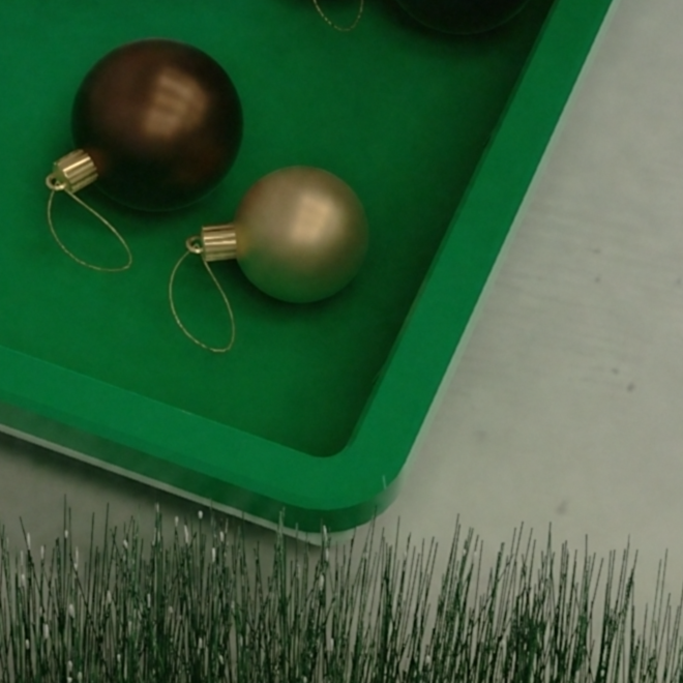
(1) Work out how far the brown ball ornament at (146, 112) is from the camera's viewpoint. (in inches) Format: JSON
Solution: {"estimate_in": 22.7}
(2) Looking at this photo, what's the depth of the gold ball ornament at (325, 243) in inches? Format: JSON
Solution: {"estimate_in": 22.5}
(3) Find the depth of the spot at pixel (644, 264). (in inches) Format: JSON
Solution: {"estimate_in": 24.3}
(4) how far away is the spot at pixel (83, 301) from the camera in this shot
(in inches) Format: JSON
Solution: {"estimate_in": 23.3}
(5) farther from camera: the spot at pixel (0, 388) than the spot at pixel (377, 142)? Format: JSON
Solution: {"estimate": false}
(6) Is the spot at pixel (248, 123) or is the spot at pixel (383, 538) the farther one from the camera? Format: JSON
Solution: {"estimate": "spot at pixel (248, 123)"}
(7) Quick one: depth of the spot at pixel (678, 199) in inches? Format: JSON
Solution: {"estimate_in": 24.8}
